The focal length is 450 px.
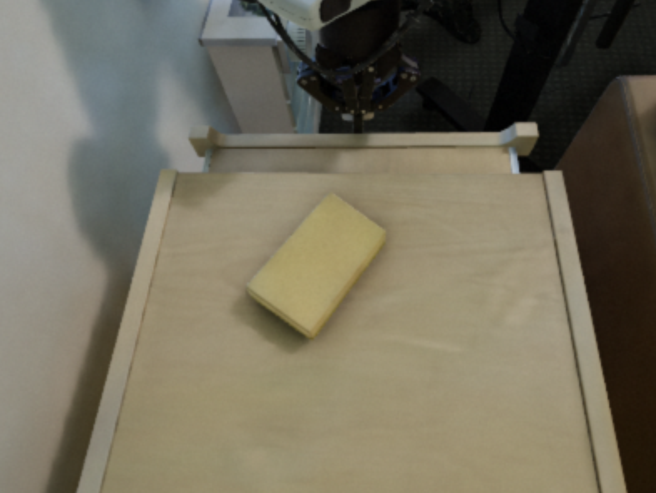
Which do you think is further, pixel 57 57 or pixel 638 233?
pixel 638 233

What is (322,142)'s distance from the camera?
0.509 meters

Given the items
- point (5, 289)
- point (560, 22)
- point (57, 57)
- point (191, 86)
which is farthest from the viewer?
point (560, 22)

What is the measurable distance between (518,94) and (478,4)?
2.534 ft

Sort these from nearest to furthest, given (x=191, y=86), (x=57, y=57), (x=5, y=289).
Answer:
1. (x=5, y=289)
2. (x=57, y=57)
3. (x=191, y=86)

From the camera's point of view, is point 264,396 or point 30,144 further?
point 30,144

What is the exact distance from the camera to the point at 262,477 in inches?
13.22

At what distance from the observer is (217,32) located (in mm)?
729

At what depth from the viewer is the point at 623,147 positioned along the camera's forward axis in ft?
1.623

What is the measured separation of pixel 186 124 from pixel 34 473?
49.2 centimetres

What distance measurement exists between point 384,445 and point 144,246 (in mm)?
274

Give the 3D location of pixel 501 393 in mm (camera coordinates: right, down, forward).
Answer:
(134, 113, 346)

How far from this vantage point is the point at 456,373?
355mm

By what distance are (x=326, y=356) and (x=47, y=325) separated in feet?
0.912

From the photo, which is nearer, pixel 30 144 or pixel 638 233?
pixel 30 144

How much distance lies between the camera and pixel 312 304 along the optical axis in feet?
1.192

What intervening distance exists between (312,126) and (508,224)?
77.7cm

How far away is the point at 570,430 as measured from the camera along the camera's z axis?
1.085 ft

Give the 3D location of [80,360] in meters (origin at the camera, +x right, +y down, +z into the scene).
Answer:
(-0.266, 0.122, 0.490)

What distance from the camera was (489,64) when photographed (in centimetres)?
145.1

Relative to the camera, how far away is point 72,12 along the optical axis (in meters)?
0.446

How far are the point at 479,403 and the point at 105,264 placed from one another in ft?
1.397

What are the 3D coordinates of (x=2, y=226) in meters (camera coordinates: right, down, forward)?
(-0.272, -0.017, 0.380)
